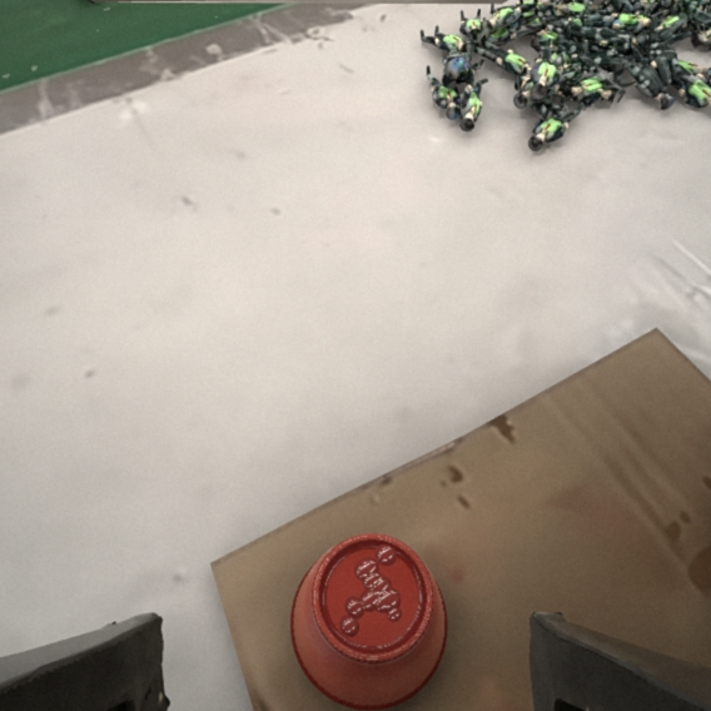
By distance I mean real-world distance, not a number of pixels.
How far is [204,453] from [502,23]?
0.24 metres

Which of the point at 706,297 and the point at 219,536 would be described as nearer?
the point at 219,536

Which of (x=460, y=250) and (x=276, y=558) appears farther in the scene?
(x=460, y=250)

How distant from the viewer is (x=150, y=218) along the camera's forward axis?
0.22 metres

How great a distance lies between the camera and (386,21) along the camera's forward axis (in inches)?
12.07

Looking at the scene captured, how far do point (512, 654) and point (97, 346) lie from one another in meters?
0.15

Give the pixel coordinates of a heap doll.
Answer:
(502, 58)

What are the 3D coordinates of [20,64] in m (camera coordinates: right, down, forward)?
(-0.168, -0.146, 0.291)

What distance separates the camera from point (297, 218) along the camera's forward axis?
0.736 feet

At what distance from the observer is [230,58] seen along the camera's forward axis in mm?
286

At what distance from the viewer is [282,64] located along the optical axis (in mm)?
284

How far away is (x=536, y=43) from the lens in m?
0.30

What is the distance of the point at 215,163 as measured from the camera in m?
0.24

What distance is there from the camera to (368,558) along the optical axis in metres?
0.12

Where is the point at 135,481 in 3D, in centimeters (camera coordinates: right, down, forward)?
(-6.3, 3.6, 16.5)

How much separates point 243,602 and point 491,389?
96 mm

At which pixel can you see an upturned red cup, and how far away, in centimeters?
(368, 652), 11.0 centimeters

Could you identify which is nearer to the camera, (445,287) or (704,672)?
(704,672)

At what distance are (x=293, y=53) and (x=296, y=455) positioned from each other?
8.56 inches
